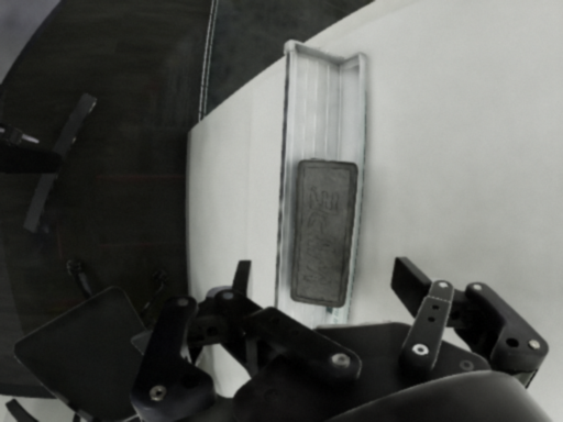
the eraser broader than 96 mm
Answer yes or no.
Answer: no
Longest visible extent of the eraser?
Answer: 124 mm
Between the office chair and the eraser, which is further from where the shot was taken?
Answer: the office chair
